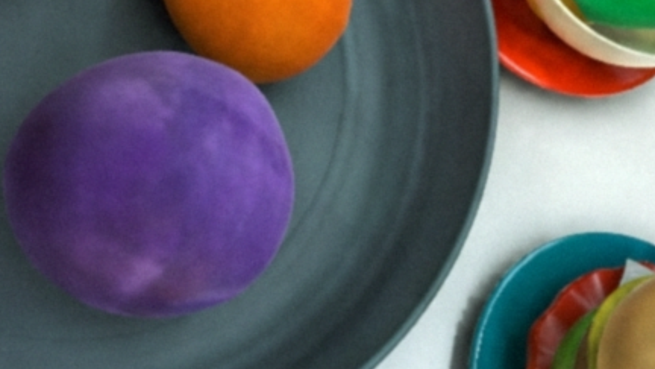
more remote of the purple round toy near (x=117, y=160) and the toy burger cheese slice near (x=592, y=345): toy burger cheese slice
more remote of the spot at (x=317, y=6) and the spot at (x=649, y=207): spot at (x=649, y=207)
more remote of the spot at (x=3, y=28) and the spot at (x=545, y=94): spot at (x=545, y=94)
